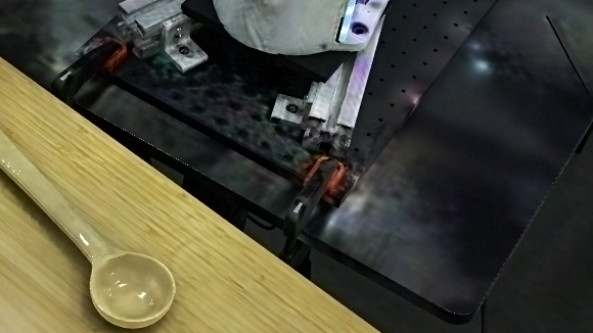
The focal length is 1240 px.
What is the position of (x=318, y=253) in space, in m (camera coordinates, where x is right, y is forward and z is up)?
(0.037, 2.083, -0.146)

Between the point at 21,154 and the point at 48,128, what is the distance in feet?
0.176

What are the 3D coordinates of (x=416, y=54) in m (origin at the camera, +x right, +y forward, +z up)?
(0.125, 1.293, 0.116)

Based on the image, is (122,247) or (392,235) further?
(392,235)

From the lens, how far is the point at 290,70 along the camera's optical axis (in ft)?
4.098

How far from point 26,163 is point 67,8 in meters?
0.308

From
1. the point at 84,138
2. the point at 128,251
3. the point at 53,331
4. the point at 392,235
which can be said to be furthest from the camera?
the point at 392,235

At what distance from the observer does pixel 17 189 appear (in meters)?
1.022

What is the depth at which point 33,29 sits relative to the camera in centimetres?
125.2

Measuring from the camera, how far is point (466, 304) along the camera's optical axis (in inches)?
43.64

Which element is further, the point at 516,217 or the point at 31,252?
the point at 516,217

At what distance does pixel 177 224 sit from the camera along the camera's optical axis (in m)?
1.024

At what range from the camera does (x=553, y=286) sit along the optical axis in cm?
211.5

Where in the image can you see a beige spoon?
(124, 280)

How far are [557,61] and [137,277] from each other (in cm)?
58.0

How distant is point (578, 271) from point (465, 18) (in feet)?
3.032

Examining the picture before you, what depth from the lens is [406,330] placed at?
2.007 metres

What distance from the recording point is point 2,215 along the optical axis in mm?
1001
